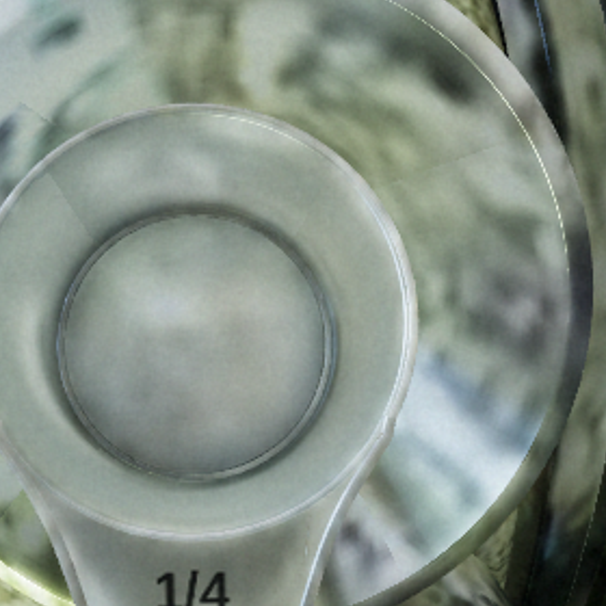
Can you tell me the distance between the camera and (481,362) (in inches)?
4.28

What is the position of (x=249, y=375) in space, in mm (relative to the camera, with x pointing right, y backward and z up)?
(-9, -89, -13)

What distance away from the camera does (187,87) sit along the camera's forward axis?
0.326 ft

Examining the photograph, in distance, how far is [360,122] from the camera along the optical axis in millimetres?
104

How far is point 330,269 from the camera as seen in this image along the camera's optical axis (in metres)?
0.090

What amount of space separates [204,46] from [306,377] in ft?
0.208

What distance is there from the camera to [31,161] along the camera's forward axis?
92 mm

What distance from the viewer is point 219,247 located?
93mm

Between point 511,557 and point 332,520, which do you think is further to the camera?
point 511,557

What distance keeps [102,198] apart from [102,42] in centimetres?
2.9

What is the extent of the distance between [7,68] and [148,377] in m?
0.059

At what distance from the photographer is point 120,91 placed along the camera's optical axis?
0.093 m

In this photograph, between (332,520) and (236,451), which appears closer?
(332,520)

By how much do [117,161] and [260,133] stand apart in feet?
0.072

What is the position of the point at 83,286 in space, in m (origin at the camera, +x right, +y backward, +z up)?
(-0.039, -0.087, 0.003)

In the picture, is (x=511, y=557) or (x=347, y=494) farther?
(x=511, y=557)

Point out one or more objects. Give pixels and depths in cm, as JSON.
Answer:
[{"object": "small metal measuring cup", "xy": [159, 362], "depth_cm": 8.7}]

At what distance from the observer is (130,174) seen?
78mm
